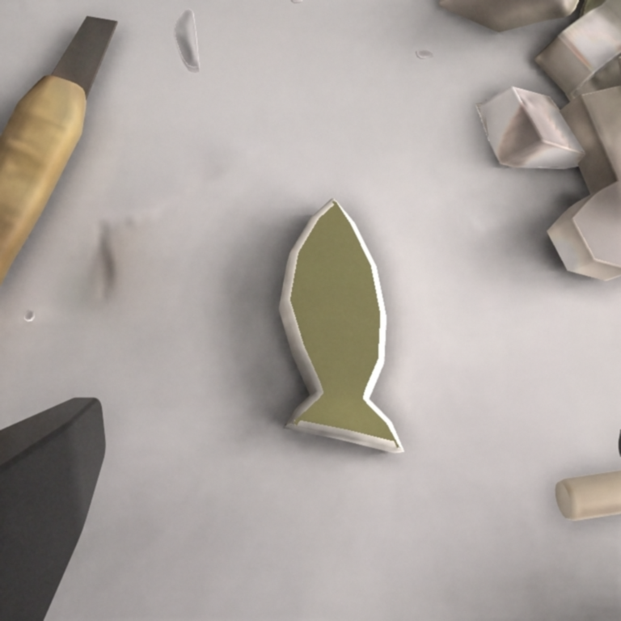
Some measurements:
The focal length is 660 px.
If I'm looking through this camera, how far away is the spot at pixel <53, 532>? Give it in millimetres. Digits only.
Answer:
91
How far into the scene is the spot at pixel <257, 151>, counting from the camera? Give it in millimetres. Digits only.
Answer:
170
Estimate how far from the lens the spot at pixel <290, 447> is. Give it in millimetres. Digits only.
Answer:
154
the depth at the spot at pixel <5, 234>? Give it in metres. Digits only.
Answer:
0.151
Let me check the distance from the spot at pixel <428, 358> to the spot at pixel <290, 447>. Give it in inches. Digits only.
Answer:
1.5
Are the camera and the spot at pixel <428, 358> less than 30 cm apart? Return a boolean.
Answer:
True
